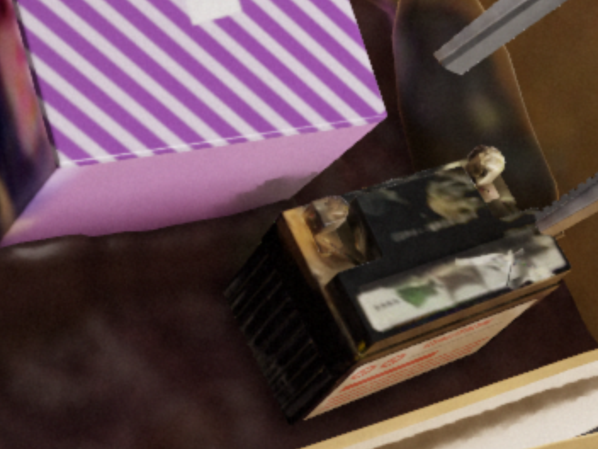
Prompt: Give the depth of the purple striped carton at (106, 73) relative to the camera. Answer in a sentence.
Response: It's about 55.1 cm away.

Prompt: Along the optical axis, what's the offset from the black battery at (342, 323) to the spot at pixel (442, 97)? Answer in a sentence.
Response: It's 12.4 cm deeper.

Prompt: Could you estimate how far the spot at pixel (306, 398) is from the camera? Tell me briefly.
Response: Roughly 64.1 cm.

